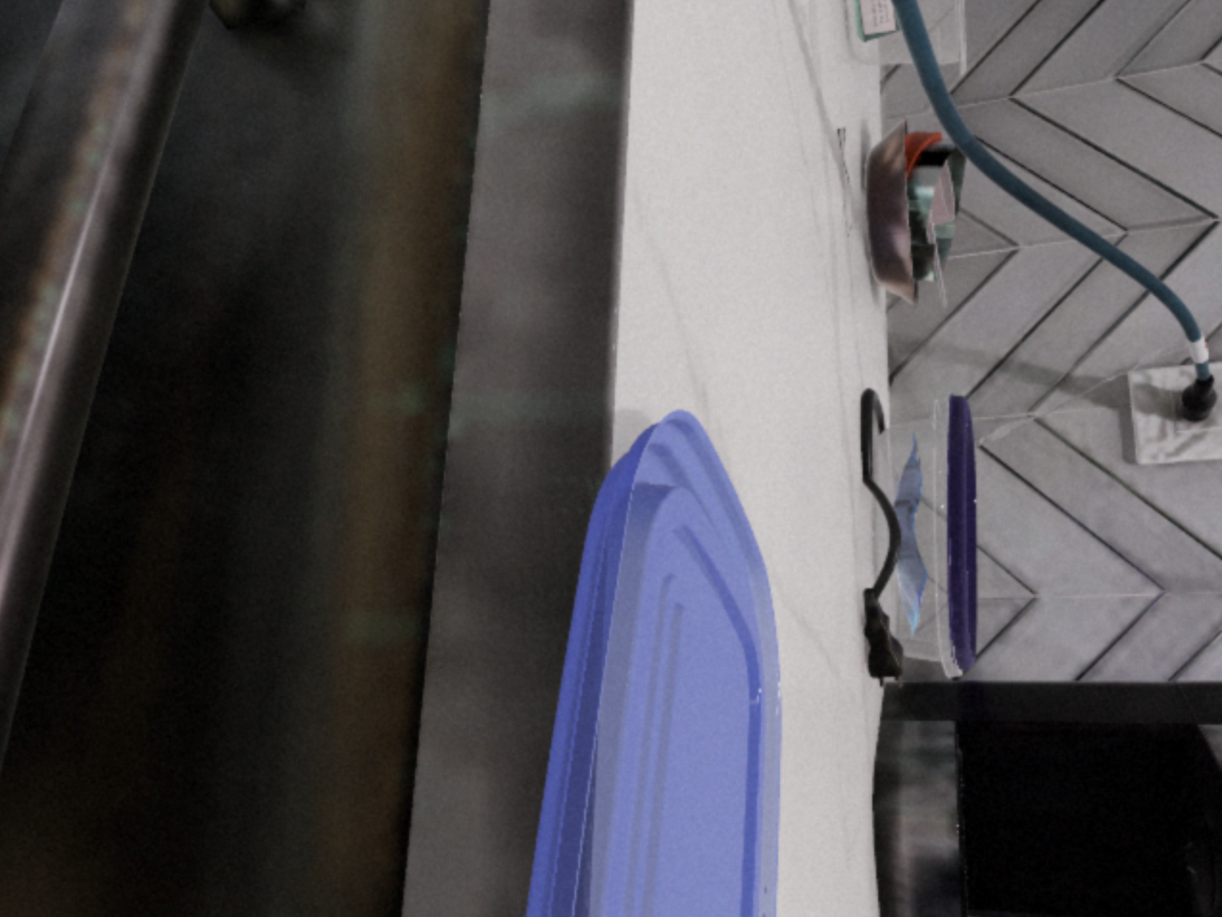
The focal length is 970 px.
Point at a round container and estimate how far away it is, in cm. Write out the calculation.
Pixel: (900, 268)
Opposite edges: (884, 136), (894, 294)
Span in the image = √((894 − 884)² + (294 − 136)²) = 158 px
True span ≈ 10.4 cm
Distance = focal length × true span ÷ span in the image = 970 × 10.4 ÷ 158 = 63.8 cm
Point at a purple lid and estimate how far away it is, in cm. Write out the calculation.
Pixel: (965, 589)
Opposite edges: (962, 396), (962, 670)
Span in the image = 670 − 396 = 274 px
True span ≈ 16.7 cm
Distance = focal length × true span ÷ span in the image = 970 × 16.7 ÷ 274 = 59.1 cm
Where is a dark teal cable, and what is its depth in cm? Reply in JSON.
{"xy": [969, 145], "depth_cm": 44.5}
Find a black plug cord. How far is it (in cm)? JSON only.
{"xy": [882, 643], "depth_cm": 51.7}
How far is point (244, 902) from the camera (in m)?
0.18
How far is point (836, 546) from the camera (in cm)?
42.8
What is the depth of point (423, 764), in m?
0.15
